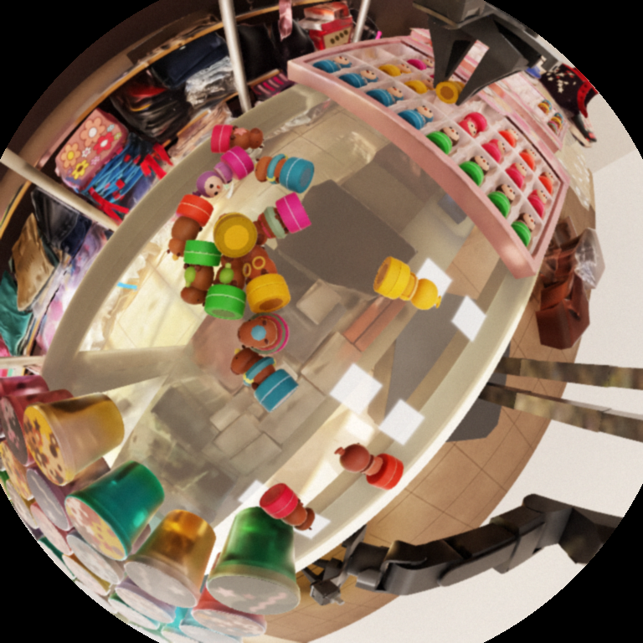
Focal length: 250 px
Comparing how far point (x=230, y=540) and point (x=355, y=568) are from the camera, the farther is point (x=355, y=568).
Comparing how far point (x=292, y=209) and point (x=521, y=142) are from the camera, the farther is point (x=521, y=142).
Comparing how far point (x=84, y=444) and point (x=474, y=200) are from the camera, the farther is point (x=474, y=200).
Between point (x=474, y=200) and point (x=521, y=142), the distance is 150 mm.
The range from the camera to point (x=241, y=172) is 132 mm.
